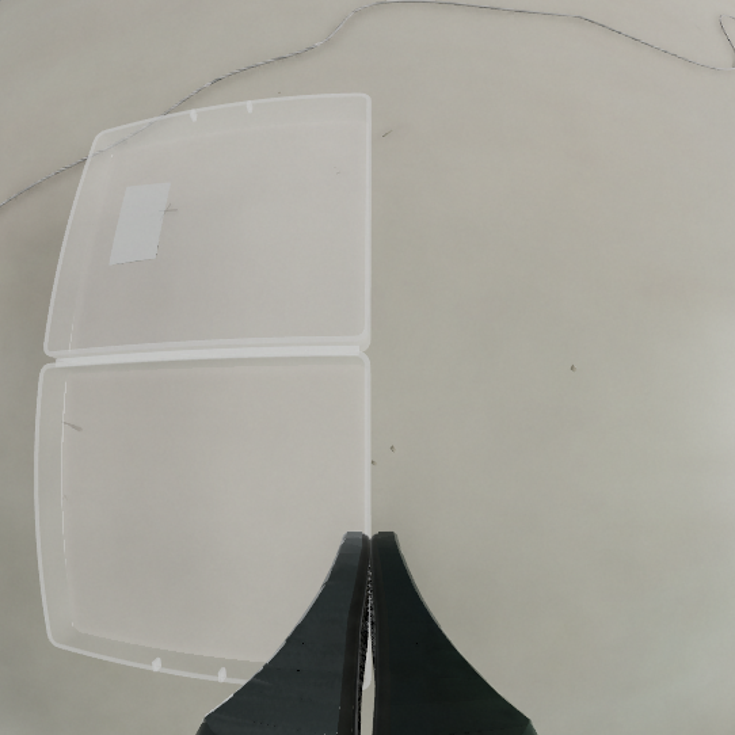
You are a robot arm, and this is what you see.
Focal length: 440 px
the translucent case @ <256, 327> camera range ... 13.2 centimetres
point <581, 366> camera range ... 16.8 centimetres
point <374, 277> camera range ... 17.6 centimetres
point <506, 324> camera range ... 17.2 centimetres
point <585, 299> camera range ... 17.4 centimetres
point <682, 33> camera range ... 22.2 centimetres
